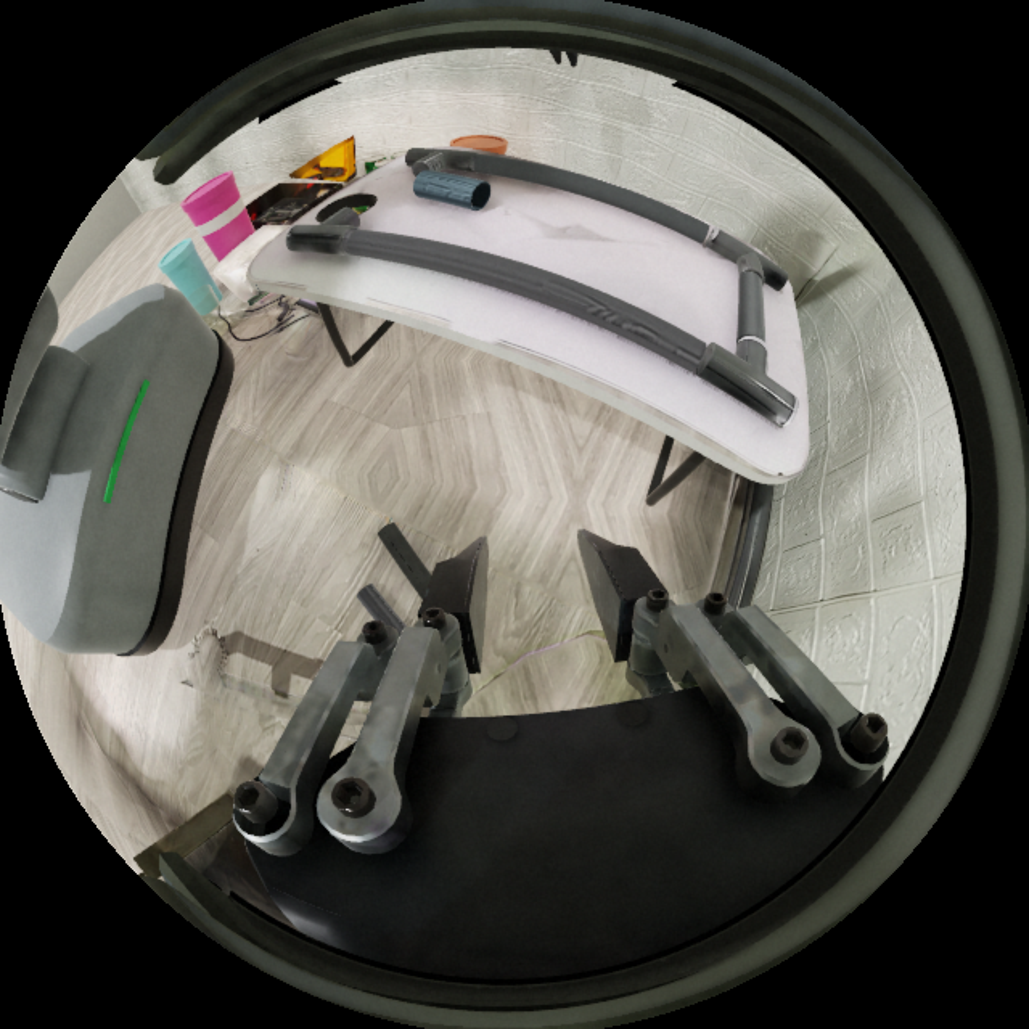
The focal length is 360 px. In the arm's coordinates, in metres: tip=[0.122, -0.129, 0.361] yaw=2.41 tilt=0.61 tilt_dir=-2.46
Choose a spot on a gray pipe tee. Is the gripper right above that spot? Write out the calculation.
Gray pipe tee: at (335, 243)
Spot straight below the gripper: (501, 586)
Offset right in the image ~ -0.148 m
Offset up in the image ~ 0.286 m
Image right, in the arm's axes = (cos(yaw), sin(yaw)) = (cos(2.41), sin(2.41)) = (-0.744, 0.668)
Image up, in the arm's axes = (-sin(yaw), cos(yaw)) = (-0.668, -0.744)
Move = offset right * image right + offset up * image up = -0.148 * (-0.744, 0.668) + 0.286 * (-0.668, -0.744) = (-0.081, -0.312) m
New position = tip + move = (0.122, -0.129) + (-0.081, -0.312) = (0.041, -0.441) m
Length of the move = sqrt((-0.081)**2 + (-0.312)**2) = 0.322 m
Lined up (within 0.02 m)? 0.322 >= 0.02, so no
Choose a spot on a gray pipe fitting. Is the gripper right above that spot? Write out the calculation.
Gray pipe fitting: at (745, 362)
Spot straight below the gripper: (501, 586)
Offset right in the image ~ 0.181 m
Offset up in the image ~ 0.128 m
Image right, in the arm's axes = (cos(yaw), sin(yaw)) = (cos(2.41), sin(2.41)) = (-0.744, 0.668)
Image up, in the arm's axes = (-sin(yaw), cos(yaw)) = (-0.668, -0.744)
Move = offset right * image right + offset up * image up = 0.181 * (-0.744, 0.668) + 0.128 * (-0.668, -0.744) = (-0.220, 0.026) m
New position = tip + move = (0.122, -0.129) + (-0.220, 0.026) = (-0.098, -0.103) m
Length of the move = sqrt((-0.220)**2 + 0.026**2) = 0.222 m
Lined up (within 0.02 m)? 0.222 >= 0.02, so no
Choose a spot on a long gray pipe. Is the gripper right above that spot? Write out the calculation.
Long gray pipe: at (516, 282)
Spot straight below the gripper: (501, 586)
Offset right in the image ~ 0.013 m
Offset up in the image ~ 0.201 m
Image right, in the arm's axes = (cos(yaw), sin(yaw)) = (cos(2.41), sin(2.41)) = (-0.744, 0.668)
Image up, in the arm's axes = (-sin(yaw), cos(yaw)) = (-0.668, -0.744)
Move = offset right * image right + offset up * image up = 0.013 * (-0.744, 0.668) + 0.201 * (-0.668, -0.744) = (-0.144, -0.141) m
New position = tip + move = (0.122, -0.129) + (-0.144, -0.141) = (-0.022, -0.270) m
Length of the move = sqrt((-0.144)**2 + (-0.141)**2) = 0.202 m
Lined up (within 0.02 m)? 0.202 >= 0.02, so no
